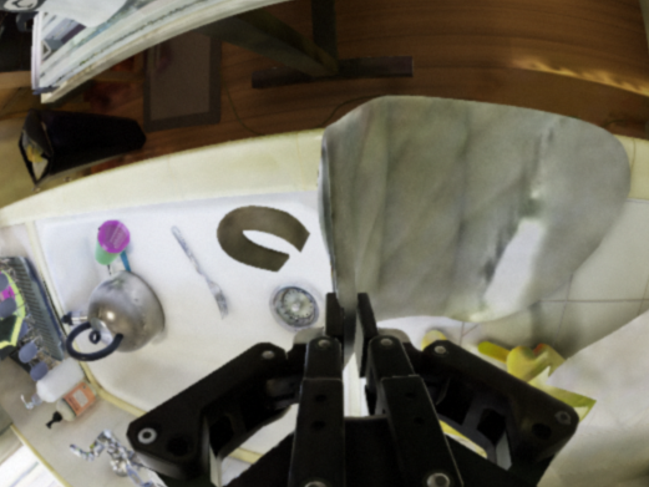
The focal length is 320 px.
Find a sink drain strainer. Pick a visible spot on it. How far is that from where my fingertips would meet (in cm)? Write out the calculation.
Where the fingertips would meet: pixel (345, 310), depth ≈ 15.2 cm
Sink drain strainer: pixel (292, 302), depth ≈ 60.2 cm
Ahead = object depth − fingertip depth = 60.2 − 15.2 = 45.0 cm
Right of the fingertips ≈ -6.7 cm
Down from the fingertips ≈ 6.2 cm
Distance = √(ahead² + right² + down²) = √(45.0² + (-6.7)² + 6.2²) = 45.9 cm
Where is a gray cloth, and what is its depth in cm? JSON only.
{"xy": [434, 208], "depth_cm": 23.1}
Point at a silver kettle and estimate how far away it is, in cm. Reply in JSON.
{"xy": [122, 292], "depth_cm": 61.0}
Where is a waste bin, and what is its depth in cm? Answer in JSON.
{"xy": [111, 136], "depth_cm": 116.7}
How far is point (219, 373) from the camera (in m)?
0.09
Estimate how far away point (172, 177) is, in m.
0.33
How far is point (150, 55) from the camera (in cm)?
123.8
